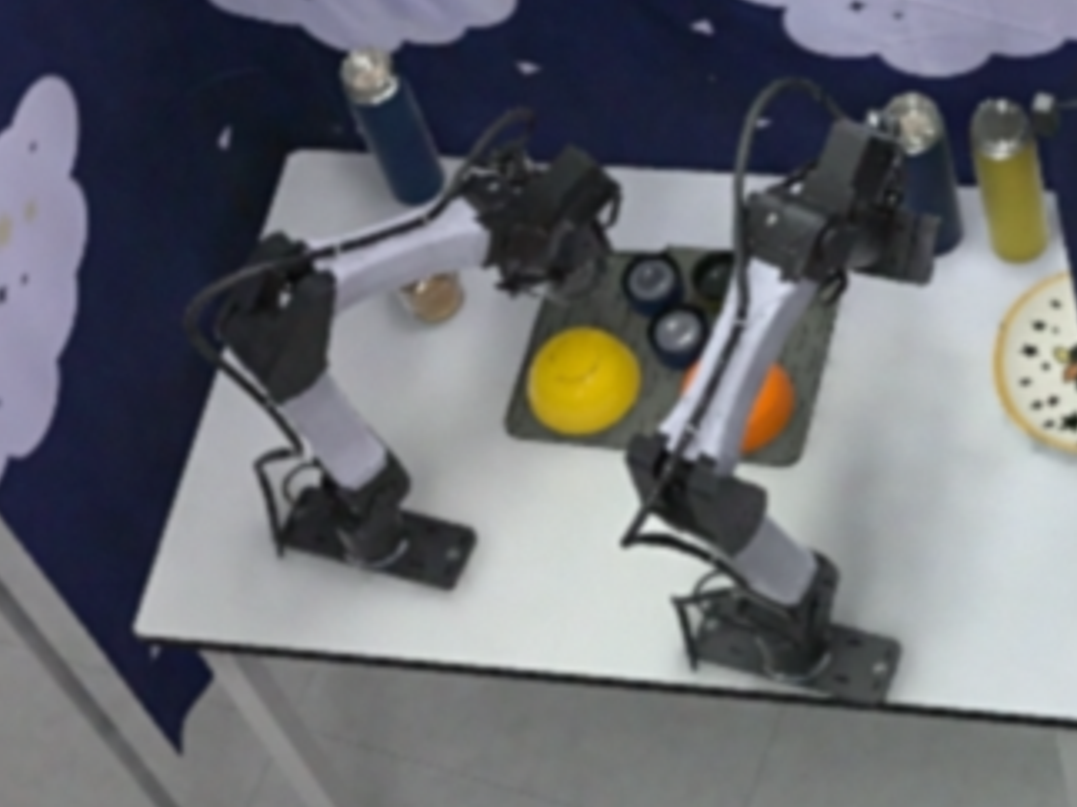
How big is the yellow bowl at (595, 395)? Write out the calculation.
True size ≈ 11.1 cm
Opposite edges: (530, 380), (639, 380)
Apparent size = 639 − 530 = 109 px
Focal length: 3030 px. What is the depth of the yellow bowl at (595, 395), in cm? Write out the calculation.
Depth = focal length × true size / apparent size = 3030 × 11.1 / 109 = 308.6 cm
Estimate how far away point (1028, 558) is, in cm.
297.8
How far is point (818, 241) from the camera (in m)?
2.560
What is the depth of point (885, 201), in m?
2.727
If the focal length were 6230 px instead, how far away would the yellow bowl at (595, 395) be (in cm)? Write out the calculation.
Depth = focal length × true size / apparent size = 6230 × 11.1 / 109 = 634.4 cm
